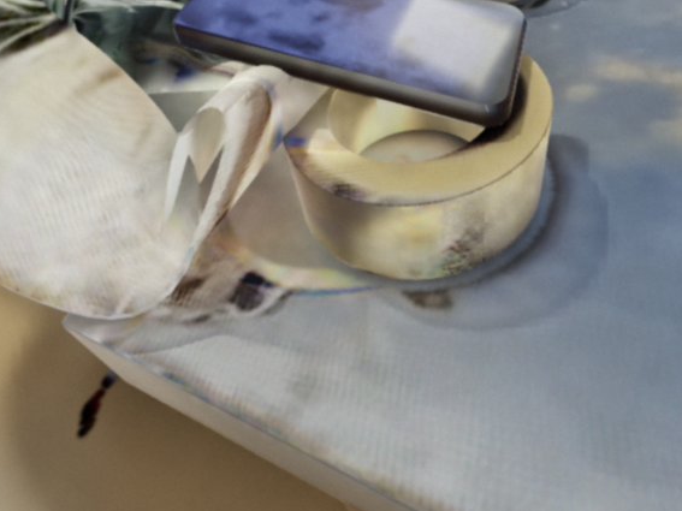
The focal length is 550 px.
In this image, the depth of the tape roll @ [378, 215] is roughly 21 cm.
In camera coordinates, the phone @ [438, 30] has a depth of 23 cm.
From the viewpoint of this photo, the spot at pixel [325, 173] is 22 cm away.
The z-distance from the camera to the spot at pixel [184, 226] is 22 cm.
